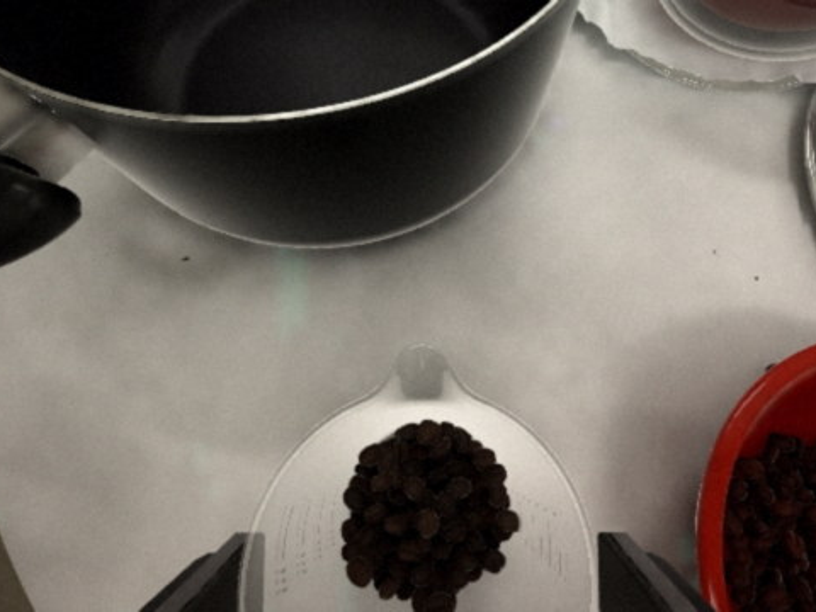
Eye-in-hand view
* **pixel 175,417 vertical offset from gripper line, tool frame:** Up 2.3 cm.
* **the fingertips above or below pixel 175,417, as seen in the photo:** Below.
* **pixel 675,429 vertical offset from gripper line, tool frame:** Up 1.7 cm.
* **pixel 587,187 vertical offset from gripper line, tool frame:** Up 14.2 cm.
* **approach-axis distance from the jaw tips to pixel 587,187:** 9.8 cm.
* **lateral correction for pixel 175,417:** Left.
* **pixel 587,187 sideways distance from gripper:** Right 8.3 cm.
